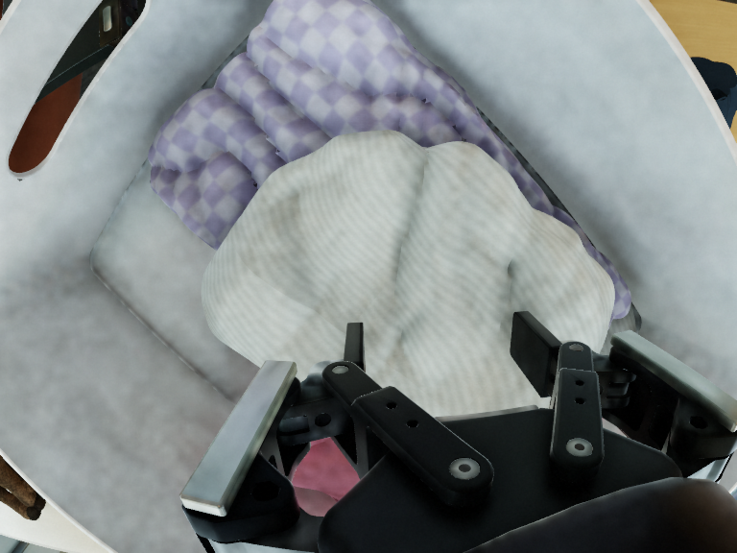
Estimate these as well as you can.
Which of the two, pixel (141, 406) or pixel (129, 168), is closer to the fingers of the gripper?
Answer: pixel (141, 406)
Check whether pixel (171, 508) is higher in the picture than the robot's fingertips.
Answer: no
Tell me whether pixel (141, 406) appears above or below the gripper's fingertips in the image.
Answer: below
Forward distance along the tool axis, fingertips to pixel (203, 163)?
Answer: 2.1 in
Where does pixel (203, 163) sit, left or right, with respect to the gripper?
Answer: left
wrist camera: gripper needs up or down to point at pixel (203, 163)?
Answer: up
